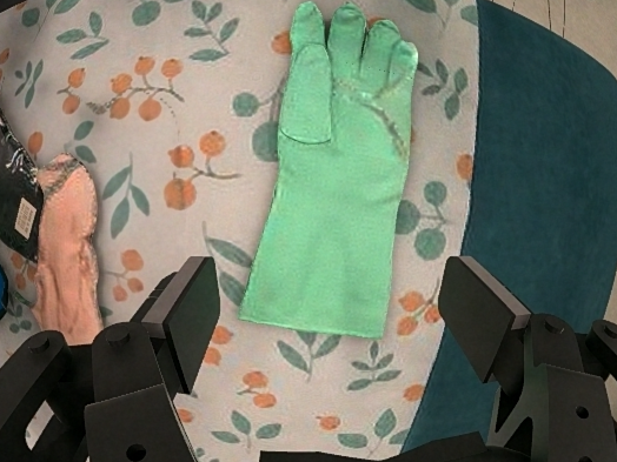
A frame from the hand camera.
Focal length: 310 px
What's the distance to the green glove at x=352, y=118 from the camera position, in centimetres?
Estimated at 23.6 centimetres.
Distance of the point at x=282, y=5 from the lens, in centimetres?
Its depth is about 22.4 centimetres.
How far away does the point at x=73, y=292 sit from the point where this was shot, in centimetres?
Roughly 23.9 centimetres from the viewpoint.
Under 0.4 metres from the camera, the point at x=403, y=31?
yes
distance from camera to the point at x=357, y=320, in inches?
The depth is 10.3 inches.
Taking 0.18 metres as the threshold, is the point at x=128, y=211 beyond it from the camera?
yes
